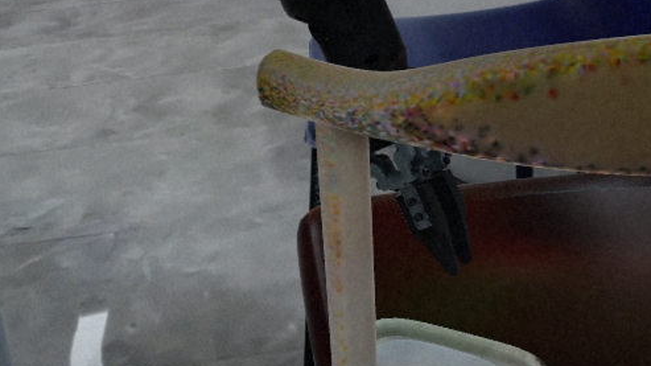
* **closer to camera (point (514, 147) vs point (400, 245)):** Point (514, 147)
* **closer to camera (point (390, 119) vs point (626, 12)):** Point (390, 119)
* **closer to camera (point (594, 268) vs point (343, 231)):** Point (343, 231)
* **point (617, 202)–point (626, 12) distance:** 351 mm
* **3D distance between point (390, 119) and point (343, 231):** 68 mm
